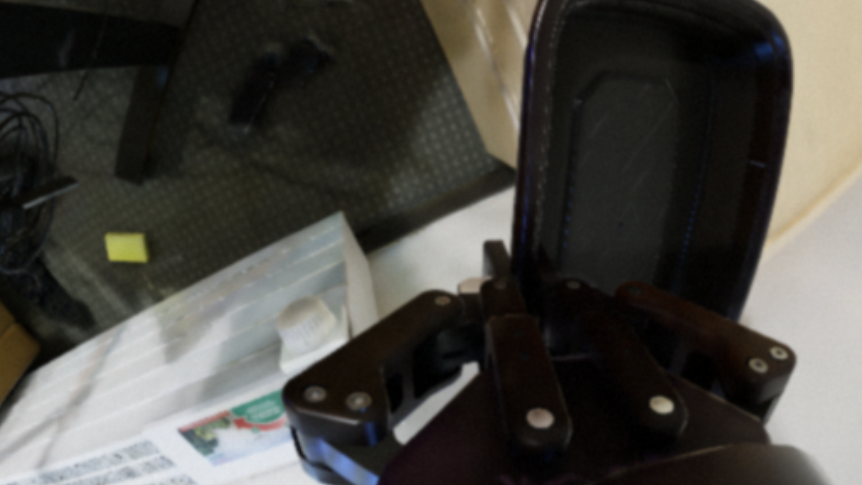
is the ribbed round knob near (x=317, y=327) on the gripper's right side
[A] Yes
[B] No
B
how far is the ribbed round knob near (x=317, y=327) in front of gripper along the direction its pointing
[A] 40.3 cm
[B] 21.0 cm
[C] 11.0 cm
B
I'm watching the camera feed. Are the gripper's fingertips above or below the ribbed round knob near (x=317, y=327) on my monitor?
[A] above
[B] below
A
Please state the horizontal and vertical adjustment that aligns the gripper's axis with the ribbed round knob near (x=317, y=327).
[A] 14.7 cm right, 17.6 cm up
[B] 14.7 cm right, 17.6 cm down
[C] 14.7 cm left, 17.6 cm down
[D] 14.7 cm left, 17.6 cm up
C
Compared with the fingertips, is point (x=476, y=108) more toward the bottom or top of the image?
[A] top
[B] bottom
A
